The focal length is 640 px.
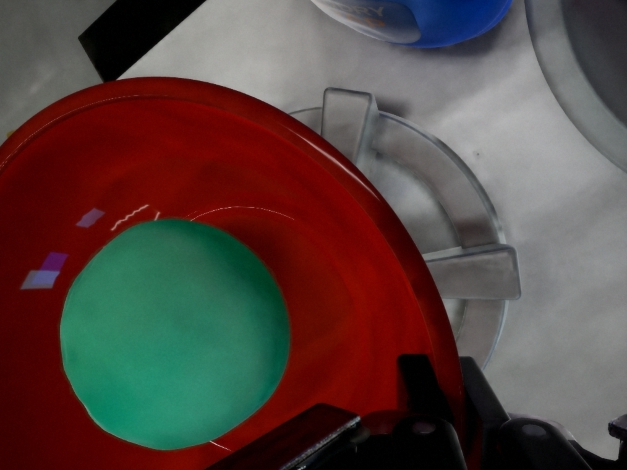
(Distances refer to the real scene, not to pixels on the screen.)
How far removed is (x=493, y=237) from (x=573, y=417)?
0.238 ft

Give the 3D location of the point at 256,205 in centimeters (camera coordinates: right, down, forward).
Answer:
(-1.8, -0.9, 20.6)

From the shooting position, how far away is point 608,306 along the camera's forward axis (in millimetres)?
222

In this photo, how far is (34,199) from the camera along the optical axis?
7.62 inches

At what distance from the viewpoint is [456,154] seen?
0.761 feet

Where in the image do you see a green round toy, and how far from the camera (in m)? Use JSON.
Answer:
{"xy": [176, 286], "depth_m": 0.161}

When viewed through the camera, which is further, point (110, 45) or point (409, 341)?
point (110, 45)

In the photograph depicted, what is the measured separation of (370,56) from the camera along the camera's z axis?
9.50 inches

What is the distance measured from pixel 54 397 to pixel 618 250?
198mm

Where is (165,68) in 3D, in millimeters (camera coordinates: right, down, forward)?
(-63, -71, 274)

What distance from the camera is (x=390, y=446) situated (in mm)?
120

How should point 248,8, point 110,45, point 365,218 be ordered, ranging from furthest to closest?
point 110,45, point 248,8, point 365,218

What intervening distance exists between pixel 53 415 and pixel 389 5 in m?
0.169

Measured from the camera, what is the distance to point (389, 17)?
0.184 meters

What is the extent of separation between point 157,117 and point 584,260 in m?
0.150

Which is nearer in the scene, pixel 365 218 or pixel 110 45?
pixel 365 218

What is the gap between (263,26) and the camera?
255 millimetres

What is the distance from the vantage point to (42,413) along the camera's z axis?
21.4 centimetres
